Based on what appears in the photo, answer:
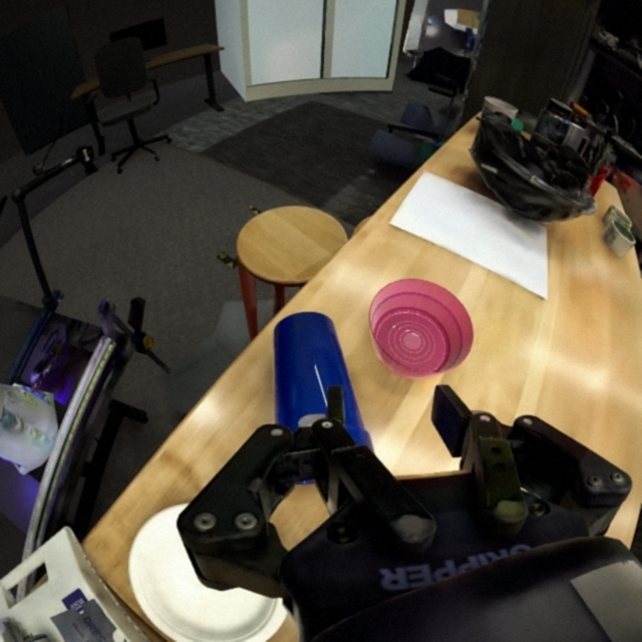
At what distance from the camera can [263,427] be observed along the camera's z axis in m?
0.110

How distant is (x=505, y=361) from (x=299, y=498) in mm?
293

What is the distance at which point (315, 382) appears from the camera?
25.6cm

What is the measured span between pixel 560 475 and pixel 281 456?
0.357 feet

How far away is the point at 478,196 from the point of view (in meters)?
0.552

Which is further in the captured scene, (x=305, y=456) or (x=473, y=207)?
(x=473, y=207)

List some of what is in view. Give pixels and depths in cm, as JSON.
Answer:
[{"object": "dressing packet", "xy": [91, 601], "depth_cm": 16.3}, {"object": "black bike helmet", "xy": [497, 159], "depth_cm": 44.8}, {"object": "pink bowl", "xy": [417, 320], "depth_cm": 38.2}]

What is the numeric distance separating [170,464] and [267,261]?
2.144ft

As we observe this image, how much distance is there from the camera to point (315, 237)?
0.914 m

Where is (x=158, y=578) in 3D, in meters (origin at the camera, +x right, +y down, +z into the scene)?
(-0.153, 0.243, 0.205)

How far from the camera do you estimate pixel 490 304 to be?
40.6 centimetres

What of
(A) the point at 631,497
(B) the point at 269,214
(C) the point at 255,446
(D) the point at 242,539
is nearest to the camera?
(D) the point at 242,539

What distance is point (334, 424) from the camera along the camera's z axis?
0.371 feet

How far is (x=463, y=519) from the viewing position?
0.218ft

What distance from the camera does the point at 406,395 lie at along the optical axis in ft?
1.090

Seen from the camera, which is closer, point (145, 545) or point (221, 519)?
point (221, 519)

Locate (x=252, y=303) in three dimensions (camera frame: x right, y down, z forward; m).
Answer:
(-0.225, -0.057, 1.027)

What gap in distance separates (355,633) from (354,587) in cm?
2.3
